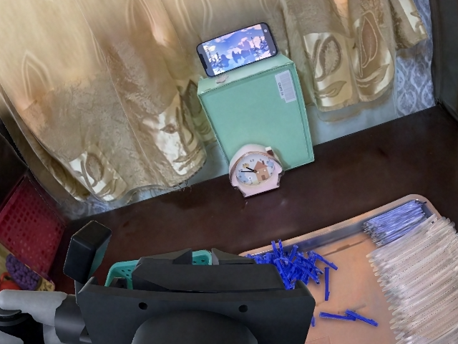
offset to the mint green box at x=235, y=112, gripper frame:
Right 5.6cm, up 14.1cm, forward 32.5cm
the phone at x=220, y=54 above/below tool axis (wrist cam):
Up 26.8cm
gripper aim correction toward the pale pink alarm clock at x=259, y=174:
Right 11.1cm, up 1.1cm
Tool tip up/down in camera frame to the spot at pixel x=127, y=105:
Up
required lateral move for the phone at x=220, y=54:
Right
nearer jaws the spot at pixel x=283, y=84 vs the spot at pixel x=357, y=225:
The spot at pixel x=357, y=225
the phone at x=220, y=54 forward offset from the fingertips along the tool axis:
33.8cm
the pale pink alarm clock at x=259, y=174 forward offset from the fingertips along the tool axis:
34.2cm
